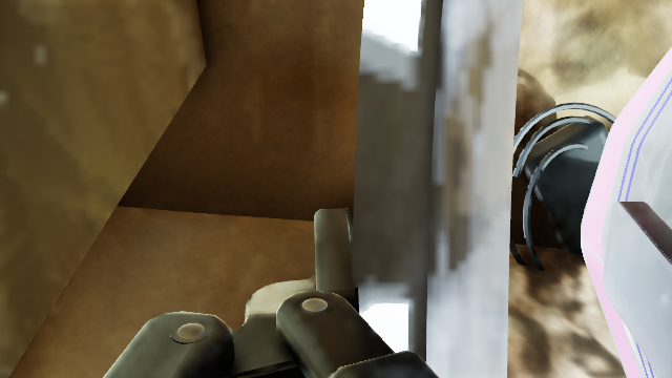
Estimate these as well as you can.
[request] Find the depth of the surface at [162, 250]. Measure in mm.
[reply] Approx. 329 millimeters.
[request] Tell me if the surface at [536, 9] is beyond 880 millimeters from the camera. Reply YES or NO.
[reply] NO.
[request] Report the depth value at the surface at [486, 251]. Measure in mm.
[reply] Approx. 123 millimeters.
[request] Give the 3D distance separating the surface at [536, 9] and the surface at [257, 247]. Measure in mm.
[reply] Approx. 166 millimeters.
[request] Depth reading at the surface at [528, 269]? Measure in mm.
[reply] Approx. 355 millimeters.
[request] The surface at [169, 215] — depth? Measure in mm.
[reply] Approx. 352 millimeters.
